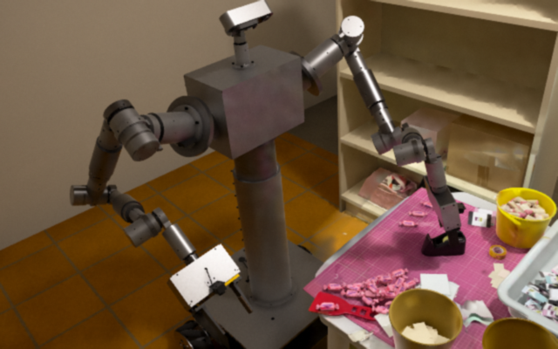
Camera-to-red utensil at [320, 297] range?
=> 4.4 feet
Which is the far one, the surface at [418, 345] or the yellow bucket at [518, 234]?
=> the yellow bucket at [518, 234]
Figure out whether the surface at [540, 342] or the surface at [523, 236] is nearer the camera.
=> the surface at [540, 342]
